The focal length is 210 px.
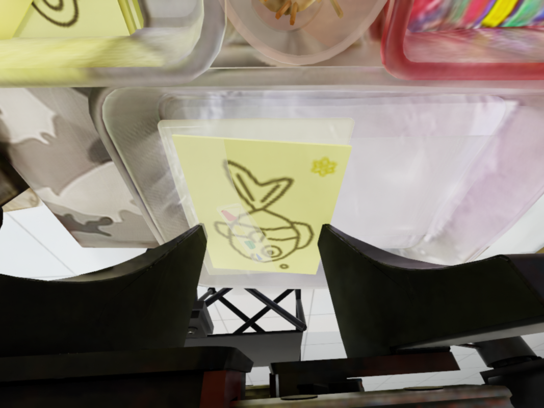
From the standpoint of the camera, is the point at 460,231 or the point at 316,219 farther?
the point at 460,231

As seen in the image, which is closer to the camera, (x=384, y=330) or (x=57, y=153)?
(x=384, y=330)

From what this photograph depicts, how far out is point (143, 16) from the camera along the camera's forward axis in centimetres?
11.7

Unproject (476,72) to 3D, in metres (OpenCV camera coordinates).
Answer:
(0.086, -0.055, 0.085)

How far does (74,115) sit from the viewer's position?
0.497 ft

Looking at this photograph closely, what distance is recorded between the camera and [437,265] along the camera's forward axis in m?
0.065

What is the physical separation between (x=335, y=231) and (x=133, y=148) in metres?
0.130

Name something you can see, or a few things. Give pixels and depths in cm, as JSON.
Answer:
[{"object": "yellow fish card", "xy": [287, 175], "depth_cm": 11.2}]

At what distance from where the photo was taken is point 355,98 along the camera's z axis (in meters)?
0.138

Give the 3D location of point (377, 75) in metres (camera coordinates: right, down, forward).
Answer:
(0.047, -0.057, 0.092)

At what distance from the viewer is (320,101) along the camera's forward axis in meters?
0.136

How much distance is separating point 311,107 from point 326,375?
134 millimetres

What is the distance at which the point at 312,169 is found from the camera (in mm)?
109

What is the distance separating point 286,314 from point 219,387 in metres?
0.471

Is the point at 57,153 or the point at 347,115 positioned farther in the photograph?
the point at 57,153

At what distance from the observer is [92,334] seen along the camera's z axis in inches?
2.16

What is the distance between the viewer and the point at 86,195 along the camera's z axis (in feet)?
0.644

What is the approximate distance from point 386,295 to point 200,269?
4.17 inches
